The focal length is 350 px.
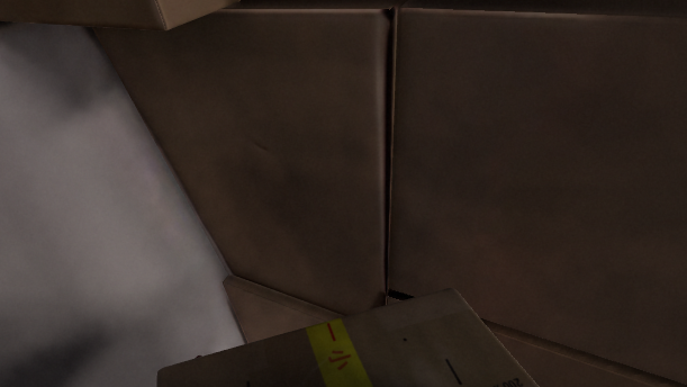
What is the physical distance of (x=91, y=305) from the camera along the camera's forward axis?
0.987ft

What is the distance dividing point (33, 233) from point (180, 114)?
14.4 cm

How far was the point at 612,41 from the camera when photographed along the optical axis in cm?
16.0

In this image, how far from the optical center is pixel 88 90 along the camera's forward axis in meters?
0.265

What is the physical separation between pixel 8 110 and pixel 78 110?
4.6 centimetres

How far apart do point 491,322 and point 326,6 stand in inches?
11.62

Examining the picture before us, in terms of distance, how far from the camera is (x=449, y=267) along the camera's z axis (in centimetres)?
29.7

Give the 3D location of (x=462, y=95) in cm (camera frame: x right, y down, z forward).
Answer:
(6.3, -5.3, 19.8)

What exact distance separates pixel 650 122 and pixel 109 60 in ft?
1.170

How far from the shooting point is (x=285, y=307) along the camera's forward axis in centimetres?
45.2

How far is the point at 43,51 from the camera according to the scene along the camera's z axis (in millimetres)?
232

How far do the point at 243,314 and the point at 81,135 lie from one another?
1.146ft

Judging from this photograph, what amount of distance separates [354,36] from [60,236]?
10.77 inches

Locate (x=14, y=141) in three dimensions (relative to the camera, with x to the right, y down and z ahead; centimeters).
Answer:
(-22.8, -3.6, 22.4)

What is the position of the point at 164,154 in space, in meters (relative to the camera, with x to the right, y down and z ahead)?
(-0.181, -0.039, 0.340)

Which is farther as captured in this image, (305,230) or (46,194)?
(305,230)

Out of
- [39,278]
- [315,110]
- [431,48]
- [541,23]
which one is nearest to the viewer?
[541,23]

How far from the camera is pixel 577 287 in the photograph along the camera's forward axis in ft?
0.849

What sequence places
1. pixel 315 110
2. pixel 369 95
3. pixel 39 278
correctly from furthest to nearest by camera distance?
1. pixel 39 278
2. pixel 315 110
3. pixel 369 95

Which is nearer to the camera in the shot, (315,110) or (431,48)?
(431,48)

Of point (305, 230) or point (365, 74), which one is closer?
point (365, 74)

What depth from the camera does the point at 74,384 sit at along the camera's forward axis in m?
0.299

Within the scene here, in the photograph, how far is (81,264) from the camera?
28.5 cm
